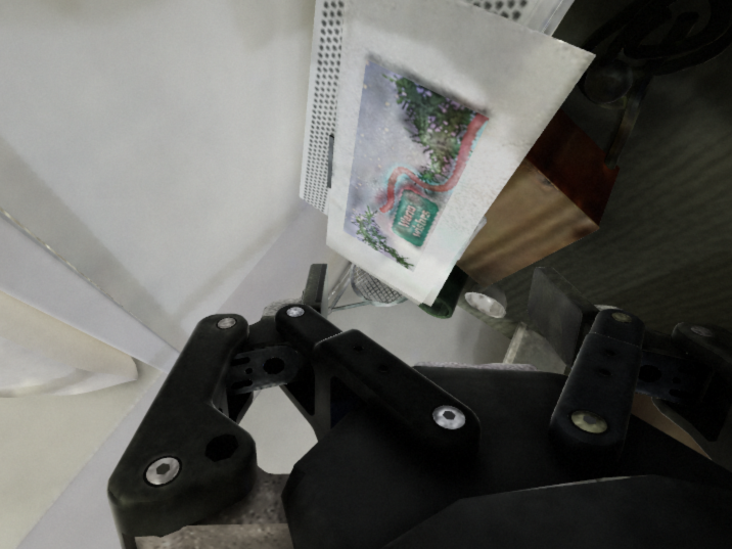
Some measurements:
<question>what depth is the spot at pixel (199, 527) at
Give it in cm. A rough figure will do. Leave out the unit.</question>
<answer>7</answer>
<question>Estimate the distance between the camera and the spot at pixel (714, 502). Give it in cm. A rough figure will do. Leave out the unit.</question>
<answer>4</answer>
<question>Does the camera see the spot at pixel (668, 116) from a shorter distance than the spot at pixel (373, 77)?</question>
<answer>No.</answer>
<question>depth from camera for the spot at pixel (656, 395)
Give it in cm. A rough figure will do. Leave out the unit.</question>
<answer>12</answer>
